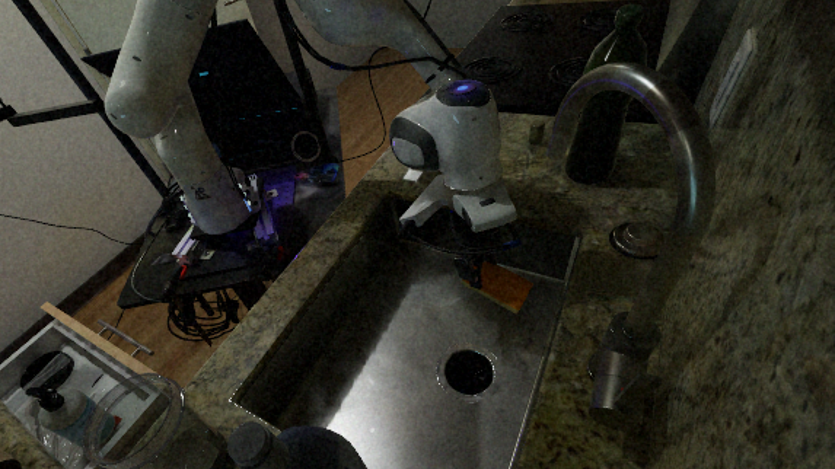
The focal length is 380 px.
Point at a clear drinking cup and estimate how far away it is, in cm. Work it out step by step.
Position in the image: (156, 410)
Opposite edges: (89, 415), (225, 440)
Size in the image = √((225 − 89)² + (440 − 415)²) = 138 px
Actual size ≈ 16.6 cm
Distance = focal length × actual size ÷ size in the image = 380 × 16.6 ÷ 138 = 45.7 cm
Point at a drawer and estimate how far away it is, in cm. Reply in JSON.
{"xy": [85, 343], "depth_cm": 81.7}
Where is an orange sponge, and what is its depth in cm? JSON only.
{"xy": [493, 286], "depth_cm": 70.5}
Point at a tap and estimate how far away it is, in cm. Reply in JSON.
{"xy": [611, 353], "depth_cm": 43.6}
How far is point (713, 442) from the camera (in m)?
0.298
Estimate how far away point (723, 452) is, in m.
0.278
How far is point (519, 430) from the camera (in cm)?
61.5
